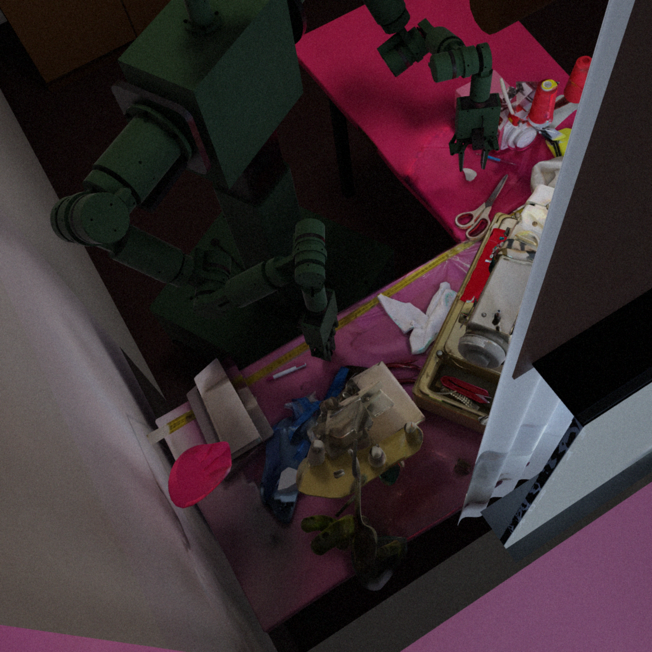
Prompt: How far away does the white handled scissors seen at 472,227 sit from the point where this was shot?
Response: 1.77 m

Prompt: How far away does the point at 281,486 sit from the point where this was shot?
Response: 1.52 m

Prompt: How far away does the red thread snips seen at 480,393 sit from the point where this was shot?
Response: 1.55 m

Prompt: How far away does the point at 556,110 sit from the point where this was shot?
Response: 1.79 m

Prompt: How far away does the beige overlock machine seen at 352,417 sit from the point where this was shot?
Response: 1.39 m

